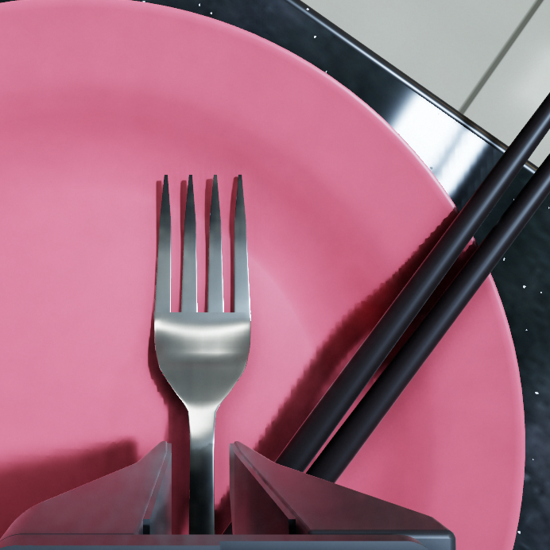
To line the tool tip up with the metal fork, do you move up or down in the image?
Up
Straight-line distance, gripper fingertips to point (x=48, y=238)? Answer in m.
0.073 m
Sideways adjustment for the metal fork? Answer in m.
0.003 m right
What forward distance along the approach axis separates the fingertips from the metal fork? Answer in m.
0.016 m
